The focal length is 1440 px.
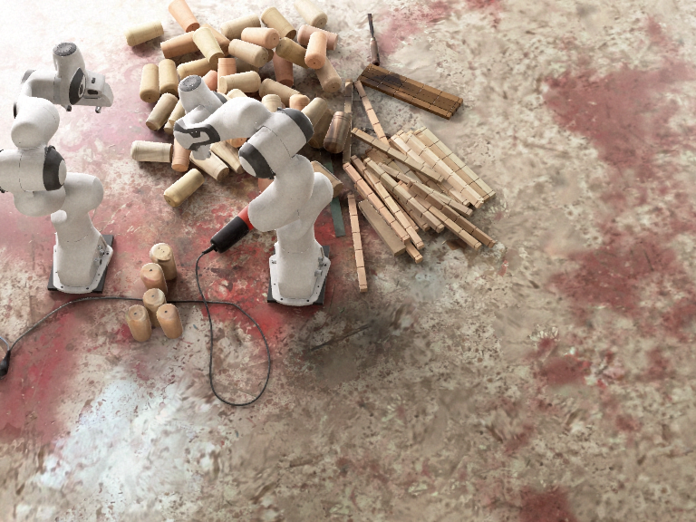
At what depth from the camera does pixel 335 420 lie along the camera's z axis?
13.584ft

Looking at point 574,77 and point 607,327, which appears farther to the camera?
point 574,77

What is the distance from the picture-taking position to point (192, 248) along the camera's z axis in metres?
4.469

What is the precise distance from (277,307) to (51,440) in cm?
77.2

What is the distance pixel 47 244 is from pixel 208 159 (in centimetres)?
57.0

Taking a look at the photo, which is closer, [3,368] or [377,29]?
[3,368]

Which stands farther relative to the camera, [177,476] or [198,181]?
[198,181]

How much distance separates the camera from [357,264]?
4.385 m

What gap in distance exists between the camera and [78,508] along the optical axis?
4.042m

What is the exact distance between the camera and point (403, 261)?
440.5 cm

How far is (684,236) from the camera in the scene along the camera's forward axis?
4400 mm

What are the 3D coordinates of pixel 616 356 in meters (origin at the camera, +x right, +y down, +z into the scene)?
(0.785, 0.279, 4.200)

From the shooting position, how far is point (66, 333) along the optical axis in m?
4.337

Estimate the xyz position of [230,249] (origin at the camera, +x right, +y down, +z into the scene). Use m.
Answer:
(-0.364, -0.035, 4.460)

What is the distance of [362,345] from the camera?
4262 millimetres

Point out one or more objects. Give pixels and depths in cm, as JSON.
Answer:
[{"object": "angle grinder", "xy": [221, 239], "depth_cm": 441.2}, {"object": "grooved stick", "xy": [449, 224], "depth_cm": 442.0}, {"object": "wooden leg", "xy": [130, 33], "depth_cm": 485.0}]

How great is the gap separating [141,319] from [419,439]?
0.880 metres

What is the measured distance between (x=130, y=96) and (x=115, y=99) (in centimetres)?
4.9
